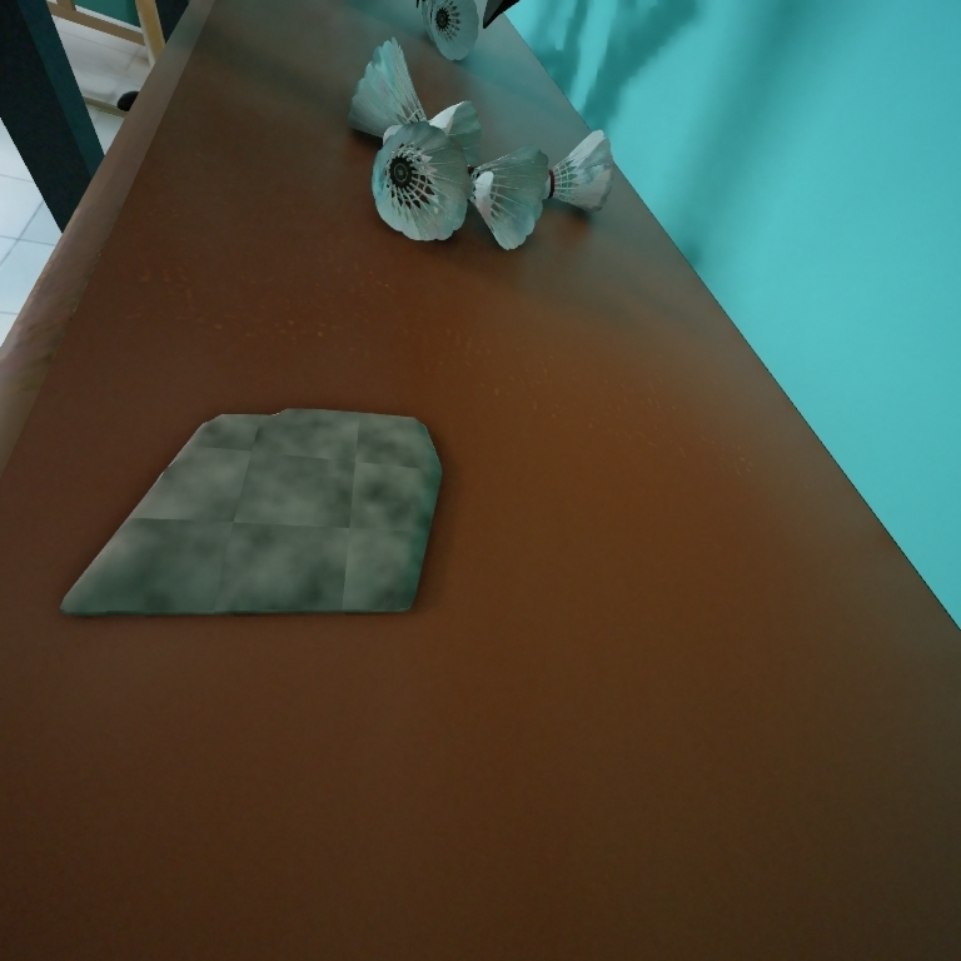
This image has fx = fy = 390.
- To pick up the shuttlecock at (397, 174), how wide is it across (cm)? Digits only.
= 7
